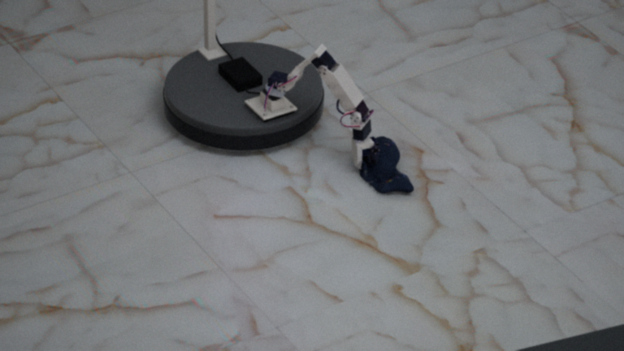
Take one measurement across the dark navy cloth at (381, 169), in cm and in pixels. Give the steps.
Actual size ≈ 8.6 cm
Edges: (361, 177), (397, 163)
Apparent size = √((397 - 361)² + (177 - 163)²) = 39 px
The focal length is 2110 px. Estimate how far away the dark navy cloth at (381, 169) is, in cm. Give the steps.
Distance from the camera = focal length · actual size / apparent size = 2110 · 8.6 / 39 = 465.3 cm
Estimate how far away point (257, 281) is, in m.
4.200
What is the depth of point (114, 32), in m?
4.950
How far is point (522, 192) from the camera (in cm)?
445.6
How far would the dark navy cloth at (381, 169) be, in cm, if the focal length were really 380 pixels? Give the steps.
Distance from the camera = focal length · actual size / apparent size = 380 · 8.6 / 39 = 83.8 cm
